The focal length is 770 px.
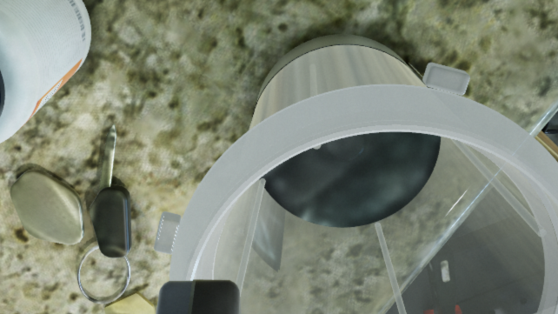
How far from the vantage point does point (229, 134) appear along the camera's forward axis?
1.092 ft

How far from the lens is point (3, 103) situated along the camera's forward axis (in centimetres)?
23.2

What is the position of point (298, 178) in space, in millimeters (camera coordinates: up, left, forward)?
(-9, -8, 304)

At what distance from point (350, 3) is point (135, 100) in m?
0.099

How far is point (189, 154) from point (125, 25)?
0.061 m

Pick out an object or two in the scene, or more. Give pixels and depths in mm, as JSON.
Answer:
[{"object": "white bottle", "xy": [41, 21], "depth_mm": 259}, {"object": "keys", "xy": [109, 230], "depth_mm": 341}]

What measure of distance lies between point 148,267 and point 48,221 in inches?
1.96

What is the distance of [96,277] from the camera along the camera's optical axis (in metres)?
0.358

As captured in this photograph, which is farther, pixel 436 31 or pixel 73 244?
pixel 73 244

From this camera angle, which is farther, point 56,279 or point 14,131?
point 56,279

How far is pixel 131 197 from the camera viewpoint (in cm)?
34.3

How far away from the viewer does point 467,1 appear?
31.2 centimetres

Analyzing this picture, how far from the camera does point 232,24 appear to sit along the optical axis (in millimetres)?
316

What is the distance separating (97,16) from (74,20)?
0.082 feet

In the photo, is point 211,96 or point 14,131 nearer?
point 14,131

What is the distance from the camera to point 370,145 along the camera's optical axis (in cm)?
29.9

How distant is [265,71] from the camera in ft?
1.059

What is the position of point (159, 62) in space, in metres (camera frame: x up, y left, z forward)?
(0.040, 0.050, 0.322)
